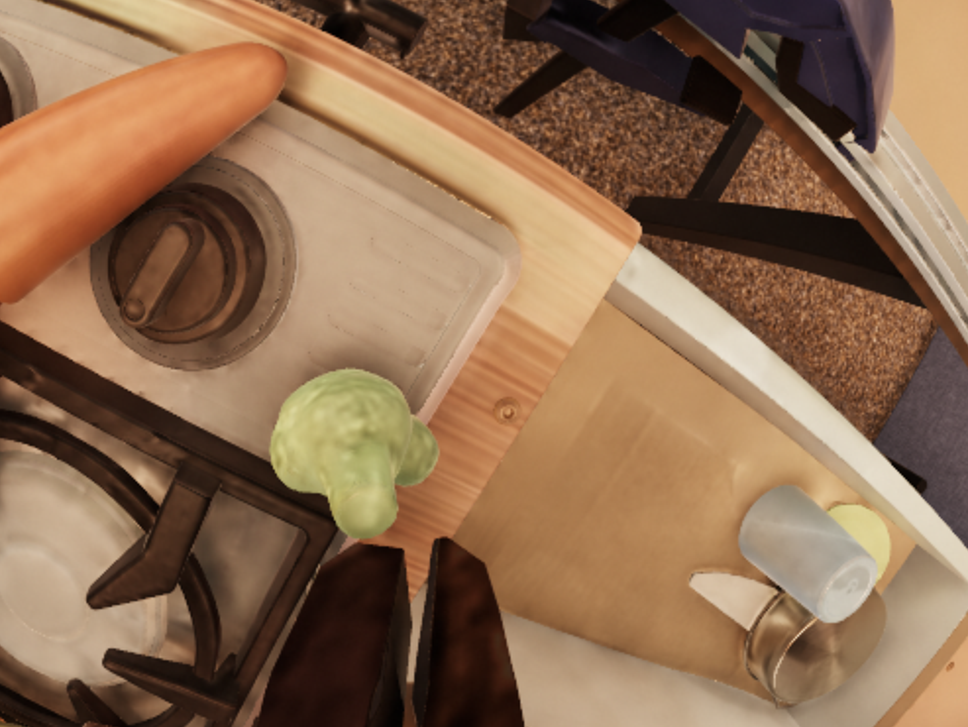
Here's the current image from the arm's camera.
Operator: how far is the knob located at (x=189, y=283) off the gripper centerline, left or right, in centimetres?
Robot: 4.5 cm to the left, more or less.
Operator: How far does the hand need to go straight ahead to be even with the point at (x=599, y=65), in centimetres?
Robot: 13.0 cm forward.
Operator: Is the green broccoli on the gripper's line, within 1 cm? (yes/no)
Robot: No
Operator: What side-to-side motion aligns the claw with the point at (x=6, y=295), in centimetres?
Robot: Something like 7.7 cm to the left.
